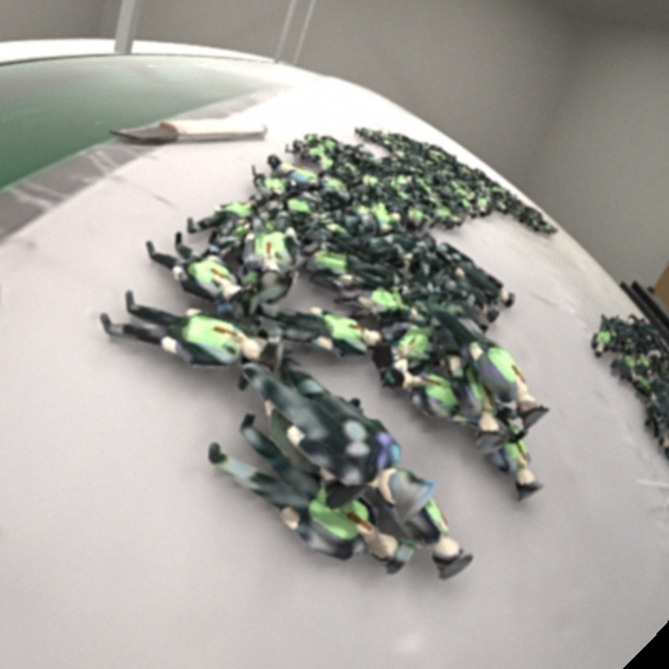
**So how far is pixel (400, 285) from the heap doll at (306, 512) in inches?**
2.7 inches

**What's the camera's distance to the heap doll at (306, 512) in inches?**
2.0 inches

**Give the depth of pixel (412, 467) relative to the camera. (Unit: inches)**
2.9 inches

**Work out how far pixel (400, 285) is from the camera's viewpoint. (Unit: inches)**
4.0 inches

